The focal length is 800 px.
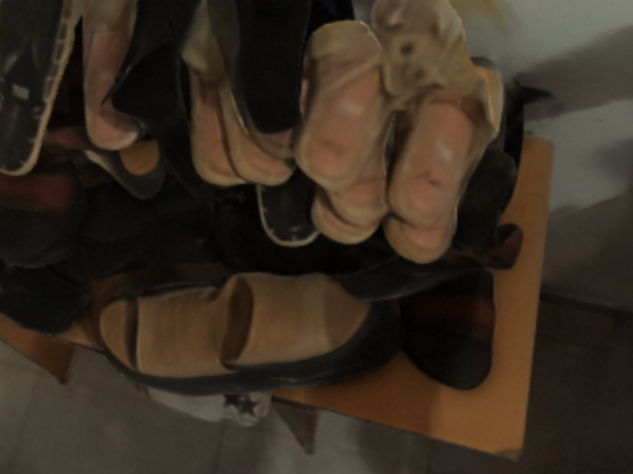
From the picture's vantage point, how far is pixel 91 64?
2.730 feet

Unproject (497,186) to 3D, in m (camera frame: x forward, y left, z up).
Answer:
(0.871, -0.186, 0.055)

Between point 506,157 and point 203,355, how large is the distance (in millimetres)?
390

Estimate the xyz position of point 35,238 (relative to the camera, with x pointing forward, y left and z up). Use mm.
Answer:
(859, 309, -3)

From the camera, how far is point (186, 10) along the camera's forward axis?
0.79 metres

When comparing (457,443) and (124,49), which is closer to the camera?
(124,49)

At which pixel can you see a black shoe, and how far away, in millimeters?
(51, 24), 788 millimeters

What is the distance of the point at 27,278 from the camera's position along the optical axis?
3.158 ft

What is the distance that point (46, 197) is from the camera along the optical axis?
851mm

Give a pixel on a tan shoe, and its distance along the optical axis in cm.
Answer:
(299,327), 87.3 cm

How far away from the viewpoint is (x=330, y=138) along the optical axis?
0.75 m

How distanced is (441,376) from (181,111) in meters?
0.43

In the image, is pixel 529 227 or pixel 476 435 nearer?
pixel 476 435

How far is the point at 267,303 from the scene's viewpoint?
0.87m

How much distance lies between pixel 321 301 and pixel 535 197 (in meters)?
0.34

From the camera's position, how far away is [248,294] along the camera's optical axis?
888 millimetres

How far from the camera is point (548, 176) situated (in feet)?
3.51

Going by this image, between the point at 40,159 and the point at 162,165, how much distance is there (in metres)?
0.14
